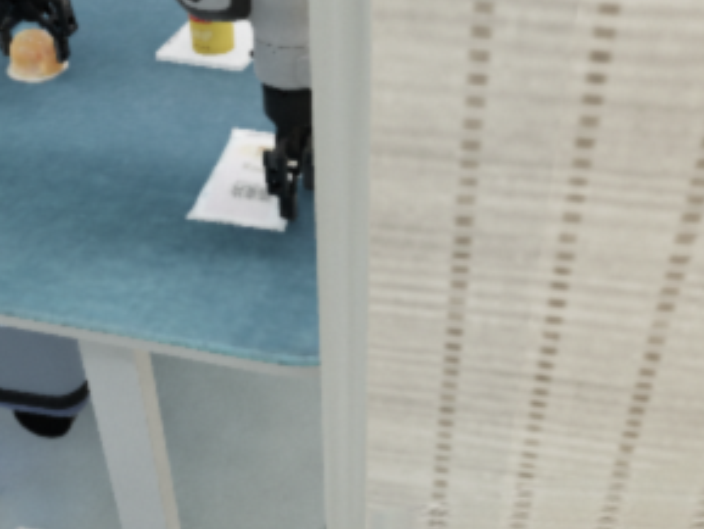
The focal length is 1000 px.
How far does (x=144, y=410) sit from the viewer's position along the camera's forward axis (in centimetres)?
138.1

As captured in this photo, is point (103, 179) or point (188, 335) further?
point (103, 179)

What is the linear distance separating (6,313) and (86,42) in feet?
2.184

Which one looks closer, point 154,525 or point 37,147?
point 37,147

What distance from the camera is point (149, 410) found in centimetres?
139.9

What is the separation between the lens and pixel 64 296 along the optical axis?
108.3cm

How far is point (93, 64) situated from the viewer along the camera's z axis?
1538 millimetres

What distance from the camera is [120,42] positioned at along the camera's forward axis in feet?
5.245

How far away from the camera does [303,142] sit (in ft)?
3.764

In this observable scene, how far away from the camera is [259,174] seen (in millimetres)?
1261

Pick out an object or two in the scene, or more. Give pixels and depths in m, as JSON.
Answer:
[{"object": "orange jelly cup", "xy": [35, 42], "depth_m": 1.486}]

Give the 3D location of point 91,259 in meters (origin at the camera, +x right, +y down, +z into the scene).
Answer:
(-0.298, -0.005, 1.137)

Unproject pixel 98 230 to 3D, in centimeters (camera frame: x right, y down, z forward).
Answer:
(-30.1, -4.0, 118.4)

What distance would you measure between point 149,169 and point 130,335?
32.3 centimetres

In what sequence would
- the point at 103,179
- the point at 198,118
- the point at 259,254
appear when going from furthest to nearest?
the point at 198,118
the point at 103,179
the point at 259,254

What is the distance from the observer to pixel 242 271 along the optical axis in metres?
1.119

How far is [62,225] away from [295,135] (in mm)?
304

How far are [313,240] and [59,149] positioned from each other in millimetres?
400
